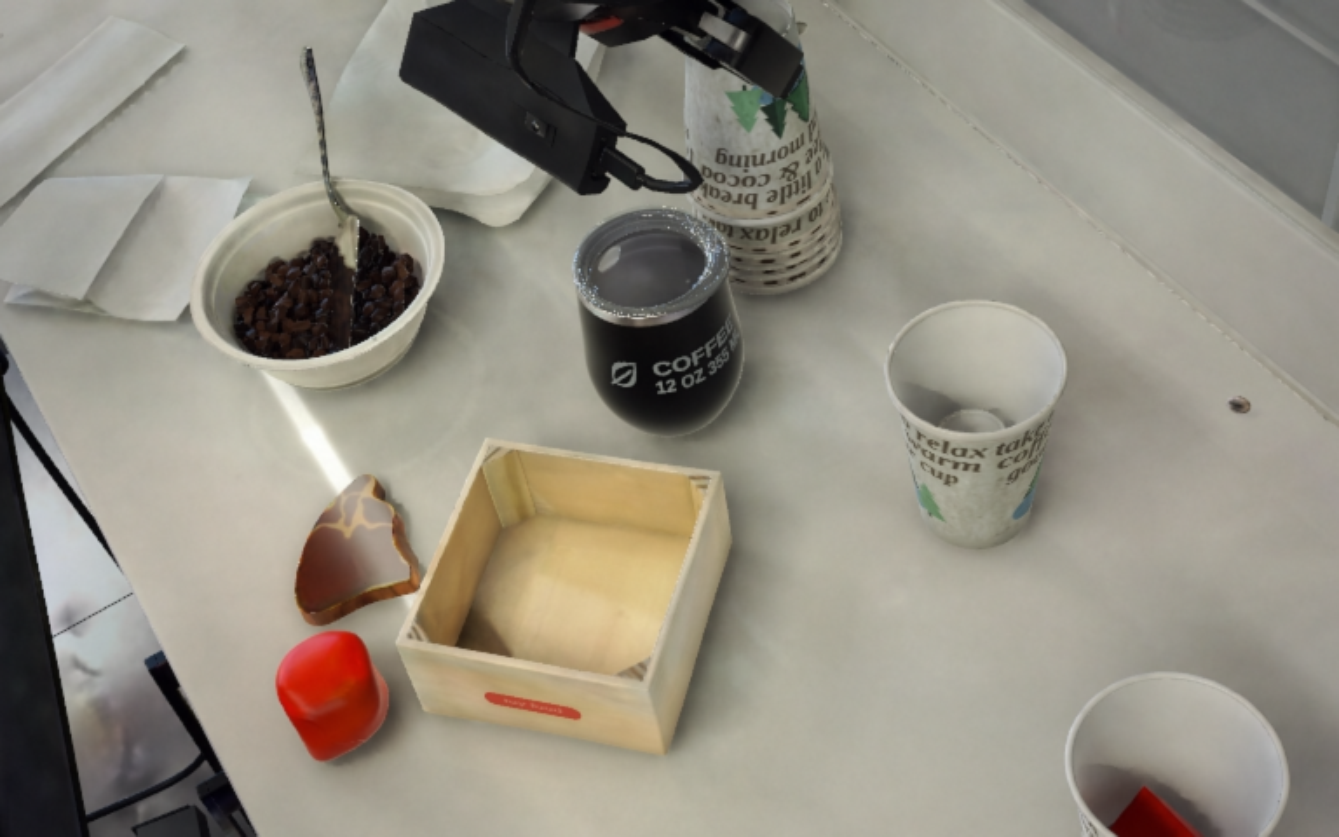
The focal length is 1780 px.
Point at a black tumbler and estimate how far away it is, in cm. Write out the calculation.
Location: (675, 255)
Edges: (574, 260), (730, 260)
Size in the image = 730 - 574 = 156 px
True size ≈ 8.5 cm
Distance = focal length * true size / size in the image = 1780 * 8.5 / 156 = 97.0 cm
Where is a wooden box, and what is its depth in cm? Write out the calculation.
Location: (560, 558)
Edges: (429, 565), (707, 616)
Size in the image = sqrt((707 - 429)^2 + (616 - 565)^2) = 283 px
True size ≈ 14.5 cm
Distance = focal length * true size / size in the image = 1780 * 14.5 / 283 = 91.2 cm
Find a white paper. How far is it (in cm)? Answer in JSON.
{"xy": [44, 100], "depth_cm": 128.3}
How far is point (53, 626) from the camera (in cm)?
207.2
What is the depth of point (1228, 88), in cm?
93.0
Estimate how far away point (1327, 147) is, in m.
0.884
